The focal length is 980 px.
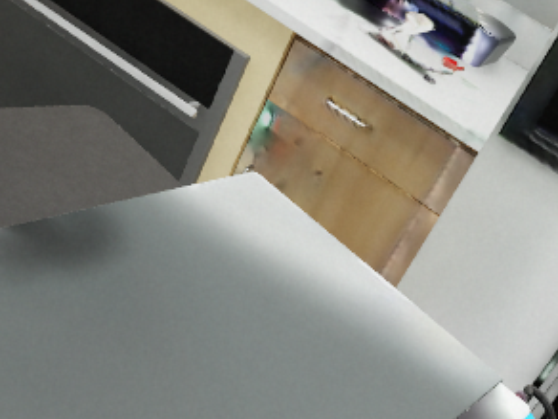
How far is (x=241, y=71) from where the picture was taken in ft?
6.595

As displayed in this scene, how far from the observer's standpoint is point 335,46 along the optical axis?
188.8 centimetres

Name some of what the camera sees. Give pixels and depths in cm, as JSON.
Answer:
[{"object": "kitchen drawer", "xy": [379, 134], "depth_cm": 189.9}]

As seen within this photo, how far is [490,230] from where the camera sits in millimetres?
1681

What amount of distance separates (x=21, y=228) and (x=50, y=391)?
12.5 cm

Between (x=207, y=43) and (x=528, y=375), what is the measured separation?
918mm

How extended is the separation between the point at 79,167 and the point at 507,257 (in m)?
0.963

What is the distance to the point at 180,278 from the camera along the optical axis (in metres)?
0.582

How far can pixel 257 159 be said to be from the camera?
6.740 feet

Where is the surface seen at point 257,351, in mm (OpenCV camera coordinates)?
(-13, 81, 556)

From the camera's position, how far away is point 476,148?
70.54 inches

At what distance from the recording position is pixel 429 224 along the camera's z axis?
189.1cm

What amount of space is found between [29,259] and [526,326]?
4.254 feet

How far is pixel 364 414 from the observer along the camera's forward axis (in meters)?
0.552

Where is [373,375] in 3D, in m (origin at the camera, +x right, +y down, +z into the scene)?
(0.057, 0.100, 0.587)
